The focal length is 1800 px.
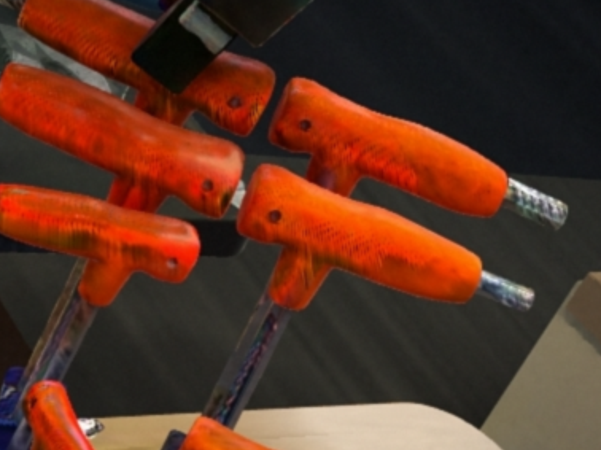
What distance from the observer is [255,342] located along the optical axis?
66.4 centimetres

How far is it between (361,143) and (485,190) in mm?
48

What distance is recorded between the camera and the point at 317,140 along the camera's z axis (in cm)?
63.9

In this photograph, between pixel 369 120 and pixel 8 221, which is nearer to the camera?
pixel 8 221

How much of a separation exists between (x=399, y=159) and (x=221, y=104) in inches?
2.66

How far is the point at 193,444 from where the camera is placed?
1.977 feet

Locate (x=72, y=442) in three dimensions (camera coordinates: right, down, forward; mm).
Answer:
(-75, 72, 595)

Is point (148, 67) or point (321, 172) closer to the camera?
point (148, 67)

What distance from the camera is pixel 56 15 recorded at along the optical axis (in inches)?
24.05

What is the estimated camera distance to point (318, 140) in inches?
25.17

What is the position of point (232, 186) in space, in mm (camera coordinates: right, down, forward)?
(-23, -13, 619)

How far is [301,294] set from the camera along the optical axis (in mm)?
646

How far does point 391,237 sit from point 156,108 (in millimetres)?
94

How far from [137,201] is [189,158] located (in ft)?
0.08

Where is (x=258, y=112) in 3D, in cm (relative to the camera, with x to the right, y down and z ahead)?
(-1.5, -3.9, 62.6)

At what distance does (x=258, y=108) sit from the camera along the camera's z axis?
2.050ft

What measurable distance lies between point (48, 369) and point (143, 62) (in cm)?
11.9

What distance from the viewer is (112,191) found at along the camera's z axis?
2.066ft

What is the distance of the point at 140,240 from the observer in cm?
60.7

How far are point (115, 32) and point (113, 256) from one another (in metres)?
0.08

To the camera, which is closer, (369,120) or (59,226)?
(59,226)
